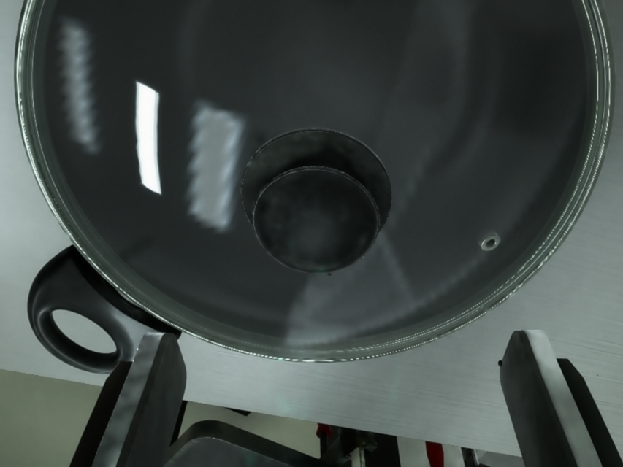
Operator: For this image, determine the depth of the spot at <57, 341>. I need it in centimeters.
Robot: Close to 27.6 cm.
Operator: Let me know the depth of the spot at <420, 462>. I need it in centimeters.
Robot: About 161.6 cm from the camera.
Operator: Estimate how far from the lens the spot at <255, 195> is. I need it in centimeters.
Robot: Looks like 19.1 cm.
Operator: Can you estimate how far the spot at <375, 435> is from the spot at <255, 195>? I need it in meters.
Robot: Close to 0.606 m.
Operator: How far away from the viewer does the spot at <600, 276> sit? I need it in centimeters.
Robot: Maybe 38.1 cm.
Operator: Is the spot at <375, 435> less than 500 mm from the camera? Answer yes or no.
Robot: no
